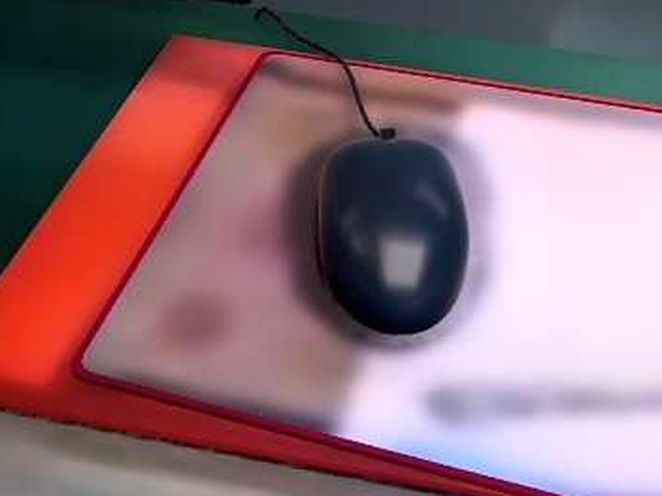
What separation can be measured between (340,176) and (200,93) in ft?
0.444

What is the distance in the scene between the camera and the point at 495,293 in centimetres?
53.3

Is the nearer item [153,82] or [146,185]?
[146,185]

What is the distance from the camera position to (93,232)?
0.566 meters

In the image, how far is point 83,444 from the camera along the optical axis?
0.482m

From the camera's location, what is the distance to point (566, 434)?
0.474 m

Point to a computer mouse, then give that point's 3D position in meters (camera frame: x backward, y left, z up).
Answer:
[364, 244], at (-0.513, -0.013, 0.001)

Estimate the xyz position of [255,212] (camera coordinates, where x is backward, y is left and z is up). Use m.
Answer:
(-0.573, 0.032, 0.015)

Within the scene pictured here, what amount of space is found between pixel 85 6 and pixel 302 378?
1.029 ft

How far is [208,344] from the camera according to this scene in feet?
1.670

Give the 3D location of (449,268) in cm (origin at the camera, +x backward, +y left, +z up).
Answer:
(-51.4, -4.6, -0.8)

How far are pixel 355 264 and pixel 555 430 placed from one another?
9.9cm

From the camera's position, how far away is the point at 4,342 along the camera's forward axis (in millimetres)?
513

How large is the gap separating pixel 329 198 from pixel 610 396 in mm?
136

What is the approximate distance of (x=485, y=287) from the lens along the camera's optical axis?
1.757ft

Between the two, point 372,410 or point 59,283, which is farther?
point 59,283

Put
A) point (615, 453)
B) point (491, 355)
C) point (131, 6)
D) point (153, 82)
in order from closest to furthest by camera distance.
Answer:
point (615, 453) → point (491, 355) → point (153, 82) → point (131, 6)

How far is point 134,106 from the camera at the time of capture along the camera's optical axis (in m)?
0.641
